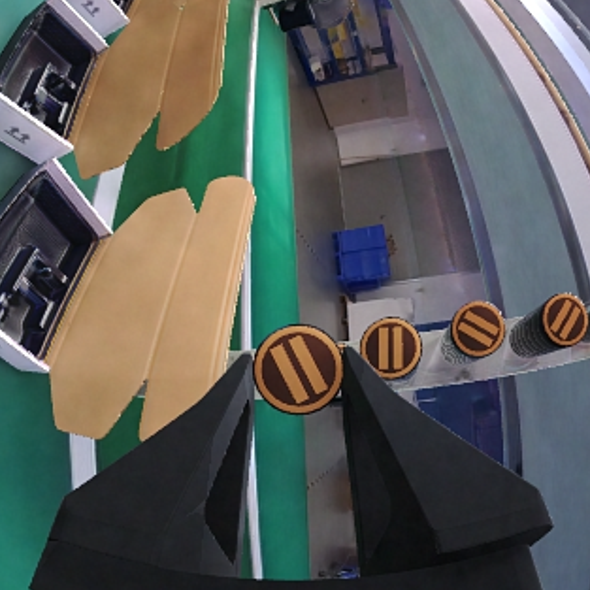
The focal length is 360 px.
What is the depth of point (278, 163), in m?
1.256
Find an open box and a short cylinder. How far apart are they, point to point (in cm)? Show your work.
Open box: at (168, 40), depth ≈ 32.4 cm
Short cylinder: at (304, 370), depth ≈ 11.0 cm
Gap across the image ≈ 31.2 cm
Depth gap = 32.4 - 11.0 = 21.4 cm
Total distance = sqrt(gap across the image^2 + depth gap^2) = sqrt(31.2^2 + 21.4^2) = 37.8 cm
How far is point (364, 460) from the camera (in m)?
0.088
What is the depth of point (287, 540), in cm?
80.4
